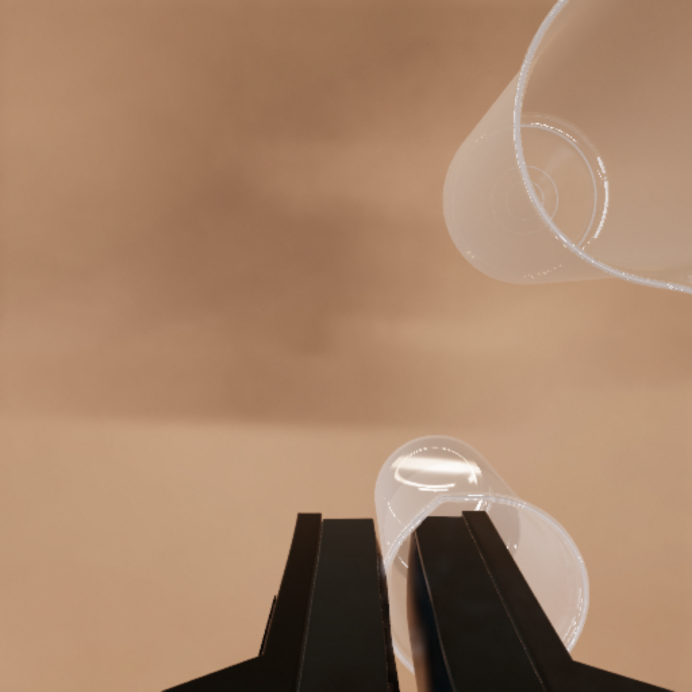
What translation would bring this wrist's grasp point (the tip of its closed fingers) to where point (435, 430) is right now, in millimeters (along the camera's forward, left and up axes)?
(119, -31, 7)

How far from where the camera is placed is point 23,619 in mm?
224

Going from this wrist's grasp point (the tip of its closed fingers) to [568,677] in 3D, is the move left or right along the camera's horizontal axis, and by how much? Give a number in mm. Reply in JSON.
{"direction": "right", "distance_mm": 17}

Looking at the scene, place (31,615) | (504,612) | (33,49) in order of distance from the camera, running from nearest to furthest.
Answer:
(504,612) < (33,49) < (31,615)

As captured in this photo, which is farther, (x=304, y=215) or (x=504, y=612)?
(x=304, y=215)

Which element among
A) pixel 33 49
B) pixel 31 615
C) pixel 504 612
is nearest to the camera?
pixel 504 612

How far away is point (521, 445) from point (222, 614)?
0.16 m

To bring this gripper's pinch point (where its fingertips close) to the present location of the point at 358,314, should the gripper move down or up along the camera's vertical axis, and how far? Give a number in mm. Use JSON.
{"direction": "up", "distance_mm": 58}

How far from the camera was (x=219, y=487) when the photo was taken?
0.716 ft

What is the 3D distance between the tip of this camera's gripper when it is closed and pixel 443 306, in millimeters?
133

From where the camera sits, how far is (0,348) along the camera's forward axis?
21.1cm

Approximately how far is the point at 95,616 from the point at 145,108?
0.746 feet

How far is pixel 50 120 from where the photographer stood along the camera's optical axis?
0.663ft

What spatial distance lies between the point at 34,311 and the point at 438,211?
180 millimetres

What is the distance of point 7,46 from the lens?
199 millimetres

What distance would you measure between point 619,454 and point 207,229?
0.683 ft

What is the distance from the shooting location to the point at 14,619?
0.733ft

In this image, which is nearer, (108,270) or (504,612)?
(504,612)

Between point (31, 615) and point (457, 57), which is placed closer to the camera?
point (457, 57)

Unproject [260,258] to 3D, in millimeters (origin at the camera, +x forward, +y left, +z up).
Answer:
(209, 37, 38)

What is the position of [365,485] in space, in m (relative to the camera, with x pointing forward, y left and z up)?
(0.219, -0.009, -0.063)

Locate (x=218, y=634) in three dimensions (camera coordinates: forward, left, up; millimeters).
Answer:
(225, 59, -134)

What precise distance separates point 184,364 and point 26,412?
7.4cm

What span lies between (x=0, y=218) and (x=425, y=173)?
0.595 feet

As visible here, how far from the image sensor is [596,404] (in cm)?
21.6

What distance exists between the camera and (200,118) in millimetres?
203

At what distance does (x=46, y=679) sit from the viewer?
8.92 inches
